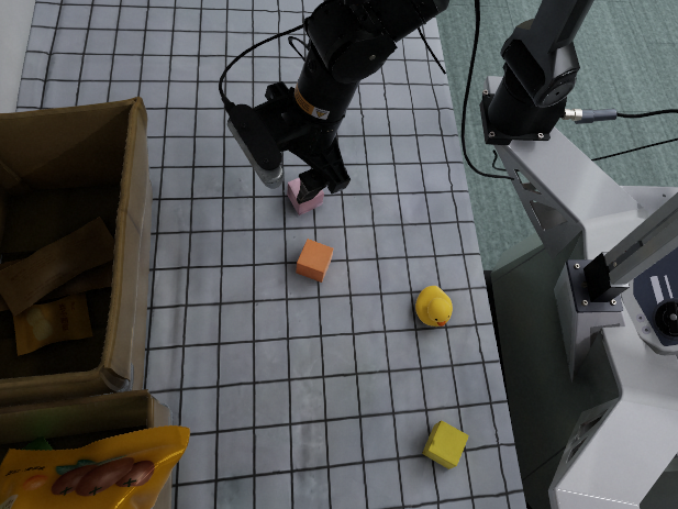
the brown packet seen at <35, 283> to the small yellow packet seen at <32, 329> dist (cm) = 4.9
the surface at <163, 44> depth estimate (cm) = 92.2
farther of the surface at <373, 80> and the surface at <70, 157> = surface at <373, 80>
distance between the surface at <224, 216> and the surface at <549, 364> (cm) = 62.8
the brown packet seen at <35, 283> camera depth (cm) = 73.9
closest to lens, the surface at <424, 144> or the small yellow packet seen at <32, 329> = small yellow packet seen at <32, 329>
